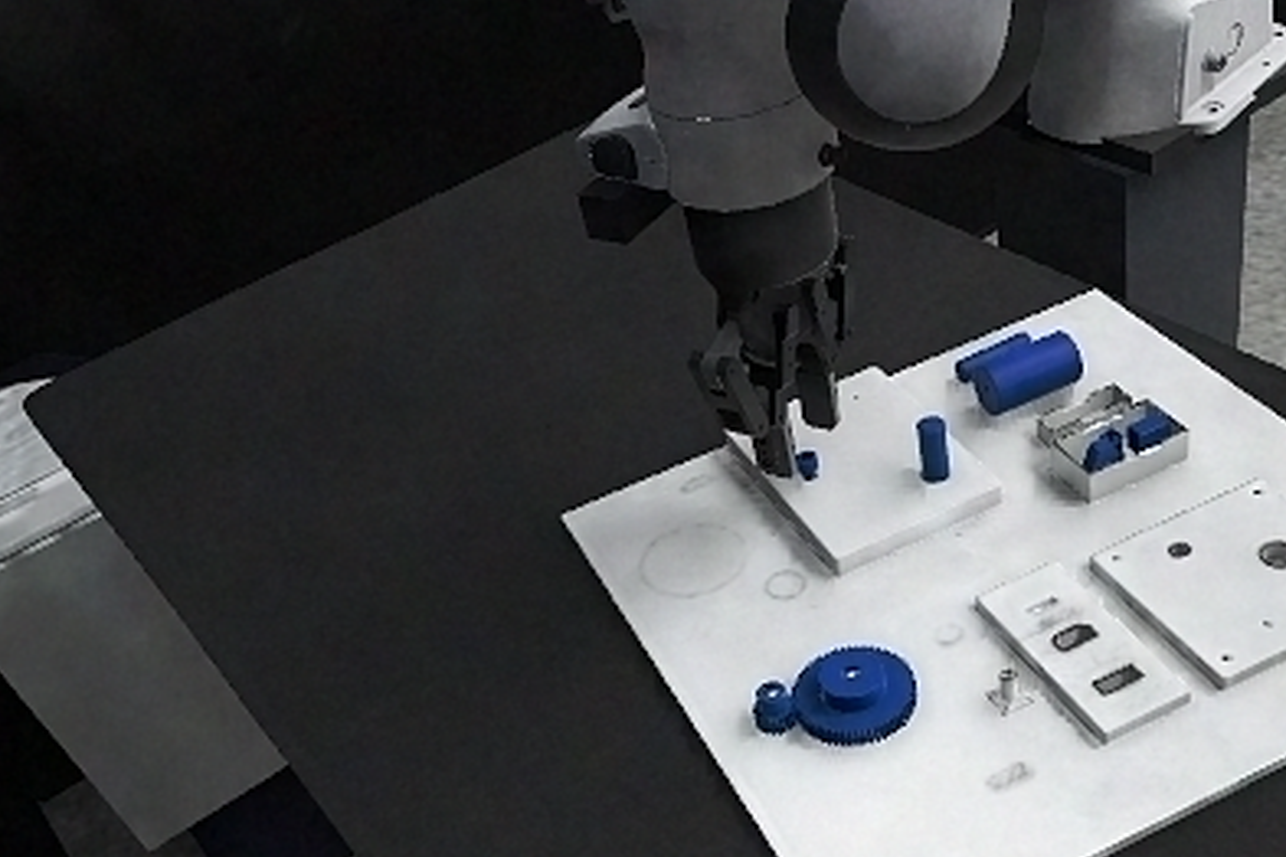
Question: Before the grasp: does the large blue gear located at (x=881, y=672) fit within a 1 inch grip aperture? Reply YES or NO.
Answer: NO

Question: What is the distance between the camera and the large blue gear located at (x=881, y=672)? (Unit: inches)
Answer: 29.3

